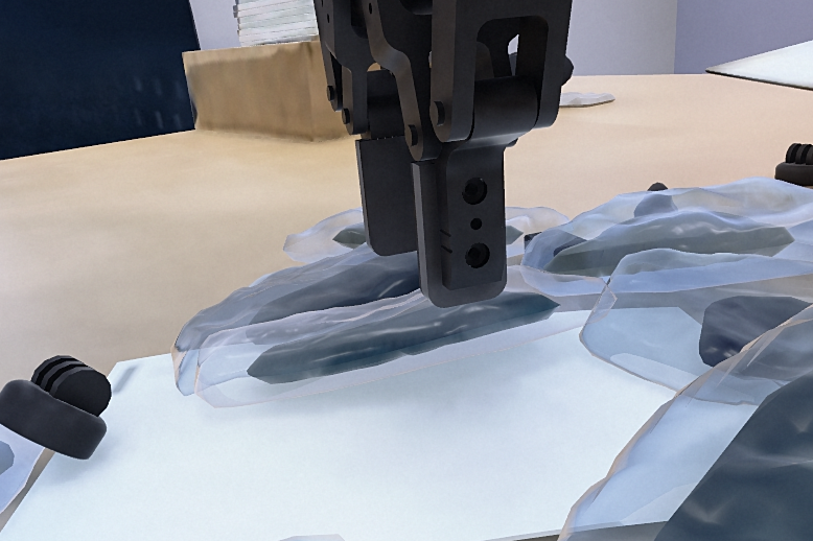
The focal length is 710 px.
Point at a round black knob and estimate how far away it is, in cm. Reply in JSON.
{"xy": [75, 394], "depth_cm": 18.0}
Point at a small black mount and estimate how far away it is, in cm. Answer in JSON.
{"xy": [810, 170], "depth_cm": 38.4}
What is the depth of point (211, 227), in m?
0.440
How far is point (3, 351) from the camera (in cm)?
27.7
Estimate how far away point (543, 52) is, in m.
0.142
